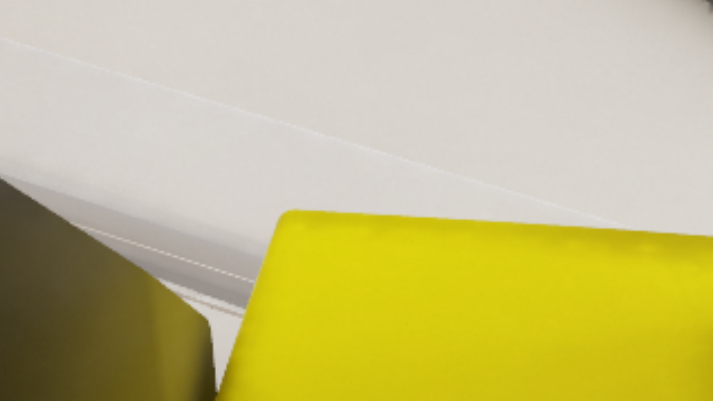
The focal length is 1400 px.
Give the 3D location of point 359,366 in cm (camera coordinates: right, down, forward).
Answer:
(0.0, 1.0, 8.4)

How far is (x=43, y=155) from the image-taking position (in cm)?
18.3

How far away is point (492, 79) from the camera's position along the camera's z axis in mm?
398

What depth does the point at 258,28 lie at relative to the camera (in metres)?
0.416

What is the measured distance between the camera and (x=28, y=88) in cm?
19.4

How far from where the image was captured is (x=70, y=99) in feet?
0.630

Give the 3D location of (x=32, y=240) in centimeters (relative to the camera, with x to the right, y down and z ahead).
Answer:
(-1.2, 0.1, 5.1)

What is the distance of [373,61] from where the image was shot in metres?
0.404

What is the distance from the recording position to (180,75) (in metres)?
0.398

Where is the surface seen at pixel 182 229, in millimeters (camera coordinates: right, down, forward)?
(-22, 4, 177)

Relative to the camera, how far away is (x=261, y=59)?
0.404m

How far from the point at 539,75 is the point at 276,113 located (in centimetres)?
7.7

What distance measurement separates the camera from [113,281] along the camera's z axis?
0.062m

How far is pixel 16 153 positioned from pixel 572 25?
26.3cm
